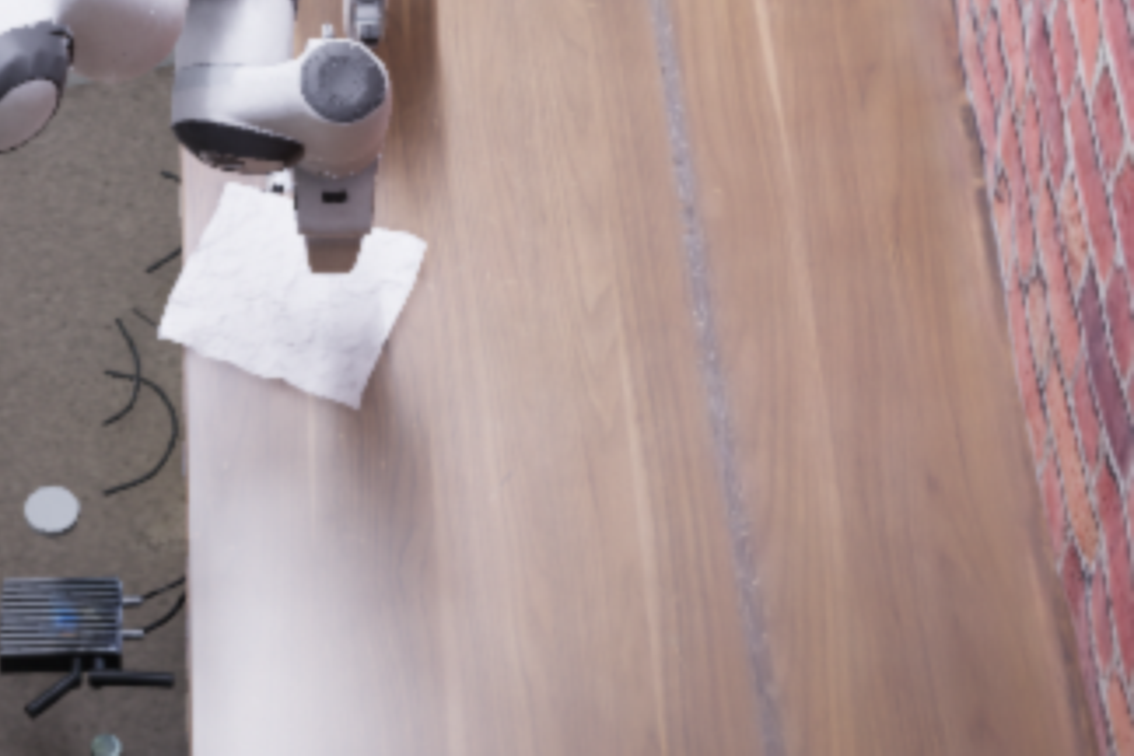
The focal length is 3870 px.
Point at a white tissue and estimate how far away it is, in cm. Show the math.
Position in the image: (253, 281)
Opposite edges: (191, 255), (391, 324)
Size in the image = √((391 − 191)² + (324 − 255)²) = 212 px
Actual size ≈ 19.6 cm
Depth = focal length × actual size / size in the image = 3870 × 19.6 / 212 = 357.8 cm
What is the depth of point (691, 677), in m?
3.237
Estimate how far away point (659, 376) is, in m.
3.443
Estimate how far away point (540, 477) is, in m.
3.370
